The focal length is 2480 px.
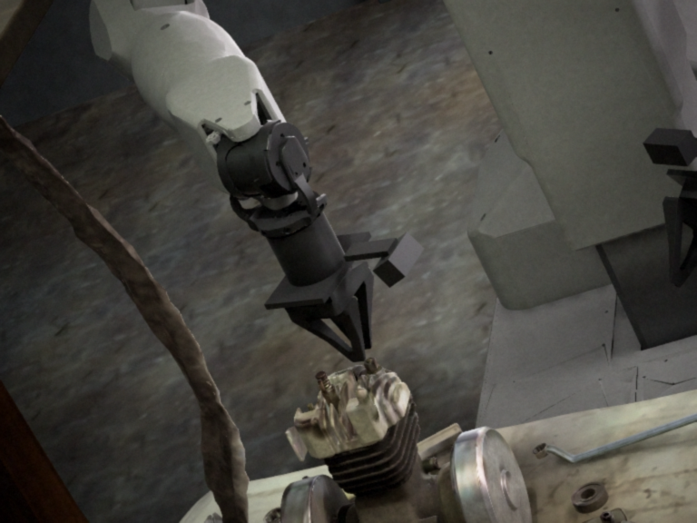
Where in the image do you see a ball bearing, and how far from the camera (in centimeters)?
(596, 496), 236.4 centimeters

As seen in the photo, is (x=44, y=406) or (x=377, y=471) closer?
(x=377, y=471)

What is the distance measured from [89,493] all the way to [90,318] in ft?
1.721

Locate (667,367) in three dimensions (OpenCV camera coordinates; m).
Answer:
(0.338, 0.112, 2.628)

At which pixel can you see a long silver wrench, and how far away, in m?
(567, 457), 2.439 m

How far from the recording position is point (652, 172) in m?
2.543

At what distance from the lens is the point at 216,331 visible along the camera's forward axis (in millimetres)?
3718

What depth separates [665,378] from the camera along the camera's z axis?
8.571 feet

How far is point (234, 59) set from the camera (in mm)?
2306

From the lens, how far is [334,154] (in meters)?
4.059

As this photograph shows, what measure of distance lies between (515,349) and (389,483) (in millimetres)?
526

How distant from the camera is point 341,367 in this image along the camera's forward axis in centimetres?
346.7

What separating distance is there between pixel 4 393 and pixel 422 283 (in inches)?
68.85

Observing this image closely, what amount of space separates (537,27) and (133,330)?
1504 mm

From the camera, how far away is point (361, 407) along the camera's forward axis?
7.373 feet

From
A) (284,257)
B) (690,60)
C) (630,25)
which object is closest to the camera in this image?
(284,257)

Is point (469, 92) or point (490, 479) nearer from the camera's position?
point (490, 479)

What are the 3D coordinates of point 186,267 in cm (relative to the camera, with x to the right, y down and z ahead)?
(-25.8, 0.9, 394.7)

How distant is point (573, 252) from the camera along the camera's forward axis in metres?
2.805
